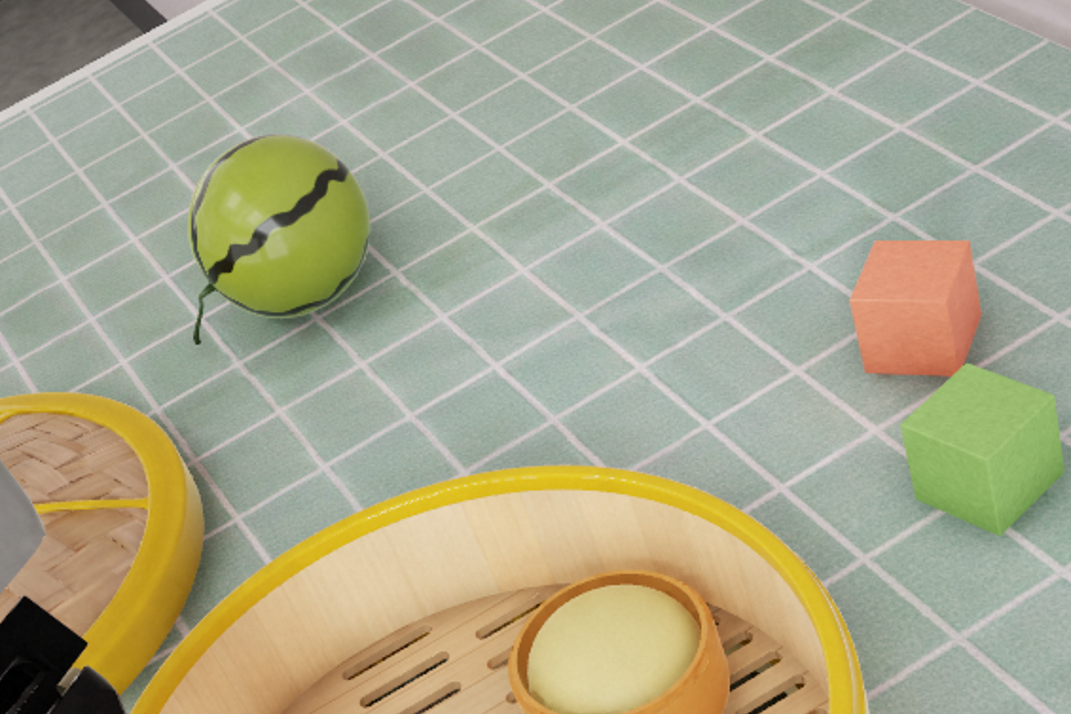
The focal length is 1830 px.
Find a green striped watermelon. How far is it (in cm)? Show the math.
Pixel: (315, 239)
Opposite edges: (273, 134), (283, 317)
Apparent span = sqrt((283 - 273)^2 + (317 - 134)^2) = 183 px
Actual span: about 7.5 cm
Distance = focal length * actual span / apparent span = 1830 * 7.5 / 183 = 75.0 cm
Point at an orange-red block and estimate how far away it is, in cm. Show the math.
Pixel: (905, 281)
Opposite edges: (915, 240), (915, 374)
Apparent span = 374 - 240 = 134 px
Actual span: about 4.6 cm
Distance = focal length * actual span / apparent span = 1830 * 4.6 / 134 = 62.8 cm
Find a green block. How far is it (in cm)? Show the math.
Pixel: (980, 413)
Opposite edges: (910, 414), (1057, 479)
Apparent span = sqrt((1057 - 910)^2 + (479 - 414)^2) = 161 px
Actual span: about 5.2 cm
Distance = focal length * actual span / apparent span = 1830 * 5.2 / 161 = 59.1 cm
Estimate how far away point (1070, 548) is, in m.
0.562
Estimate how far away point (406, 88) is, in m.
0.906
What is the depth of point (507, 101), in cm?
86.6
